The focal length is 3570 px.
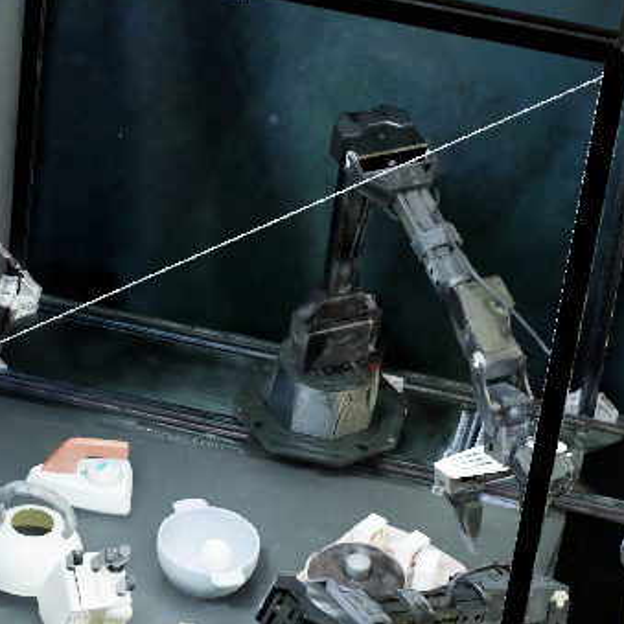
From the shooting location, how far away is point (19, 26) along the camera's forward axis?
14.183 ft

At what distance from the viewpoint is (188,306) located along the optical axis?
15.042ft

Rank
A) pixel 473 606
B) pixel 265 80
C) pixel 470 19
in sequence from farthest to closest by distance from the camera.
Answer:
pixel 265 80 → pixel 473 606 → pixel 470 19

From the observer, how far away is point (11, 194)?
14.735 feet

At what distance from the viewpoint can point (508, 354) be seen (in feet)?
12.934

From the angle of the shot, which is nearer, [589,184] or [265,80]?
[589,184]

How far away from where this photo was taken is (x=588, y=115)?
424.8cm

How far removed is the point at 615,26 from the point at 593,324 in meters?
0.406

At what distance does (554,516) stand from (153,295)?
617mm

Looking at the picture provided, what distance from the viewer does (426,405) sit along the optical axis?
4.491 metres

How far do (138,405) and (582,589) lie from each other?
2.273 feet

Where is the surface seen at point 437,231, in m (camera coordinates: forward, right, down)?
(4.025, 0.141, -0.091)

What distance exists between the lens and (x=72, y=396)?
14.496 feet

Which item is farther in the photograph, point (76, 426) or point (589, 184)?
point (76, 426)

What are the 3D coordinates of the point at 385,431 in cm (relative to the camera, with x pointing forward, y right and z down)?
(436.9, 9.0, 14.7)

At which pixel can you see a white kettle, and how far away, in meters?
(2, 549), 4.095 meters

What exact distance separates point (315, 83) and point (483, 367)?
1.972ft

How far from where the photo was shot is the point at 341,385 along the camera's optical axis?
4.310m
